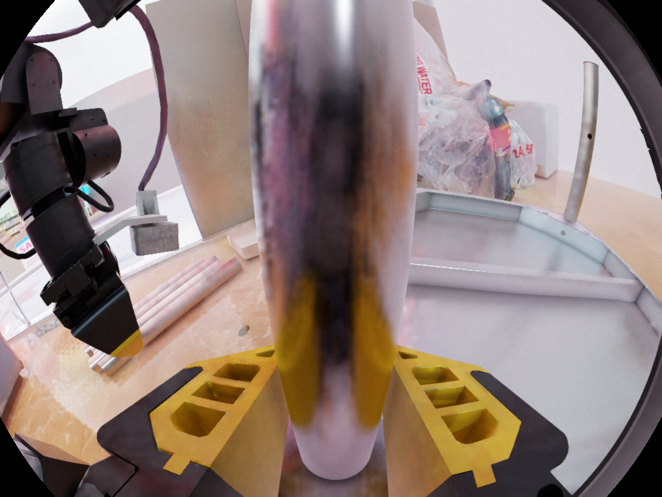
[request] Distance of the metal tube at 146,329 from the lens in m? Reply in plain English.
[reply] By my estimate, the metal tube at 146,329 is 0.367 meters from the camera.
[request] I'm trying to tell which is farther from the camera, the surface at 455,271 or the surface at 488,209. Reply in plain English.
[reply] Looking at the surface at 455,271 and the surface at 488,209, the one further back is the surface at 488,209.
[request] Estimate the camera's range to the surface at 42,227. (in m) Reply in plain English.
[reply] The surface at 42,227 has a depth from the camera of 0.098 meters.
